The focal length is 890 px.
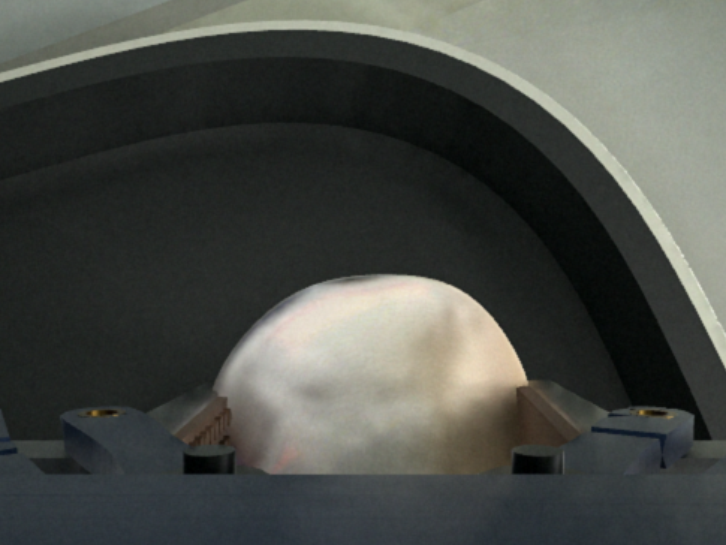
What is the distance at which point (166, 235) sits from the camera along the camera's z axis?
272mm

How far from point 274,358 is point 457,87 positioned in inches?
4.94

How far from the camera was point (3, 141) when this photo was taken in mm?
267

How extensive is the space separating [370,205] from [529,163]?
0.167 ft

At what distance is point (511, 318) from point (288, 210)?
76mm

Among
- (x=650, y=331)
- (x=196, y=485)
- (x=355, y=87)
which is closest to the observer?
(x=196, y=485)

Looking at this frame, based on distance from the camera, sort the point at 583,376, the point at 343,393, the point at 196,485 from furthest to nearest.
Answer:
1. the point at 583,376
2. the point at 343,393
3. the point at 196,485

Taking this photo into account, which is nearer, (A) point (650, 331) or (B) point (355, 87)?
(A) point (650, 331)

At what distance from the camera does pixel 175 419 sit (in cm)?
13.5

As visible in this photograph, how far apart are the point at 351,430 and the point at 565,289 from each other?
0.124 m

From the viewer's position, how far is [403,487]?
62mm

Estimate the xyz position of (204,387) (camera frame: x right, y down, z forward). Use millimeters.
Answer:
(-30, 21, 167)

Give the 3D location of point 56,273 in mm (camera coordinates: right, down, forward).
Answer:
(-92, 0, 268)

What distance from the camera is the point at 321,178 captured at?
27.9 centimetres

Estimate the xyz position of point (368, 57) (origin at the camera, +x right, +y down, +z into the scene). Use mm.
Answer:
(2, -63, 263)

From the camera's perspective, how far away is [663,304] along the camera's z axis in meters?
0.227

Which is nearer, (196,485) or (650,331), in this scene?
(196,485)

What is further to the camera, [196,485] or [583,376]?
[583,376]

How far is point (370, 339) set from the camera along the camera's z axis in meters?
0.164

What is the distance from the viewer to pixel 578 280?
25.4cm

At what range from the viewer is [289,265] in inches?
10.51

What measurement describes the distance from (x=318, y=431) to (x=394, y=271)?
0.117 metres

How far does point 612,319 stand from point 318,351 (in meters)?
0.112
